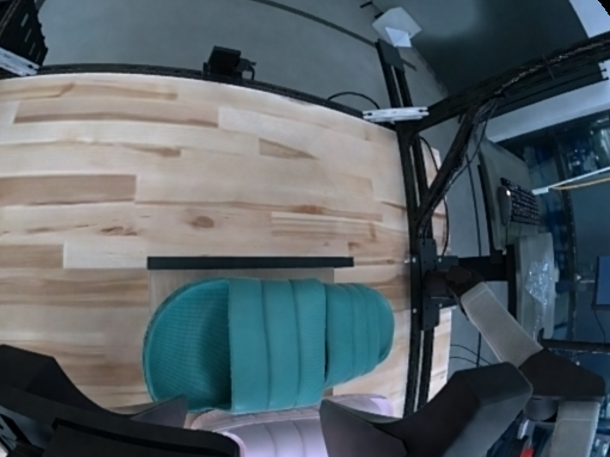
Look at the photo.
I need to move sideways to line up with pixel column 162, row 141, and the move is 5.7 in left.
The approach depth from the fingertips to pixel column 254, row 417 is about 2.1 in.
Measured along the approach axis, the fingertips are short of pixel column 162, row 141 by 13.0 in.
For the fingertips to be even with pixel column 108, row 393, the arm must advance 5.4 in.
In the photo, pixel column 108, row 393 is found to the left of the gripper.
